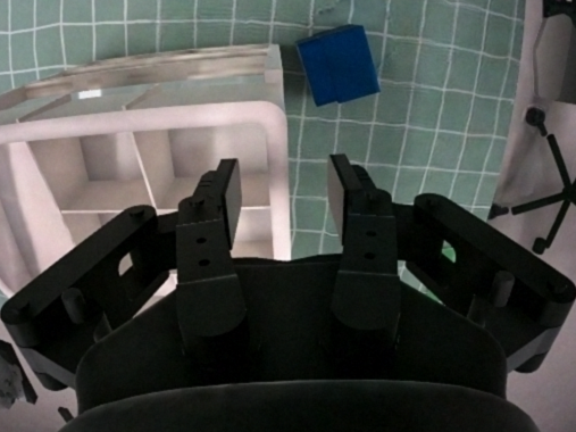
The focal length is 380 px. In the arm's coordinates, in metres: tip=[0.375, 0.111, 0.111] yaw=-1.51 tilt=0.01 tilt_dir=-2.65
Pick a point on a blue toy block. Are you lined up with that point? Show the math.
Blue toy block: pixel (347, 77)
Going straight down, the gripper lands at: (283, 172)
Offset right in the picture ≈ 0.060 m
Offset up in the picture ≈ 0.011 m
Picture right, in the arm's axes = (cos(yaw), sin(yaw)) = (cos(-1.51), sin(-1.51)) = (0.061, -0.998)
Picture up, in the arm's axes = (-sin(yaw), cos(yaw)) = (0.998, 0.061)
Move = offset right * picture right + offset up * picture up = 0.060 * (0.061, -0.998) + 0.011 * (0.998, 0.061) = (0.015, -0.059) m
Goal = tip + move = (0.375, 0.111) + (0.015, -0.059) = (0.390, 0.052) m
Distance to move = sqrt(0.015^2 + (-0.059)^2) = 0.061 m
Lined up (within 0.02 m)? 0.061 >= 0.02, so no
